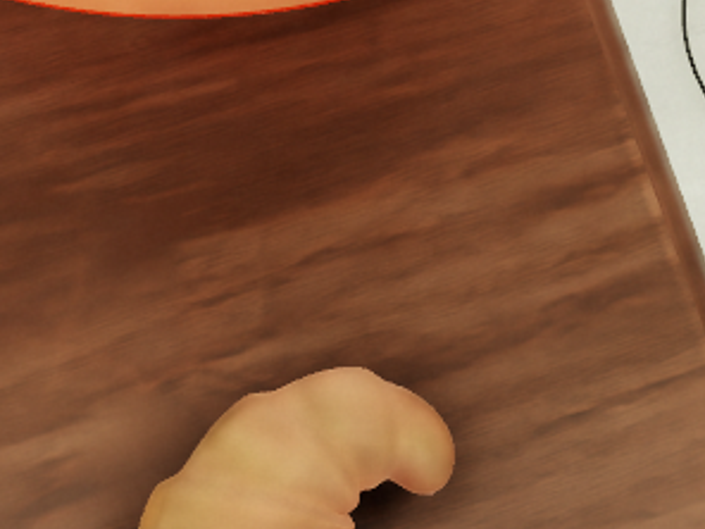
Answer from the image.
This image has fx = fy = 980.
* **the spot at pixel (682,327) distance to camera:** 15.0 cm.
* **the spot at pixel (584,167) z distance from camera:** 15.1 cm.
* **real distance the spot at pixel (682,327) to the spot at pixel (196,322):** 7.3 cm.
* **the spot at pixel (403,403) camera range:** 13.6 cm.
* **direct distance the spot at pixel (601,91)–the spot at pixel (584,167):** 1.2 cm.
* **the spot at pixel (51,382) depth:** 14.5 cm.
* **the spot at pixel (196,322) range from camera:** 14.7 cm.
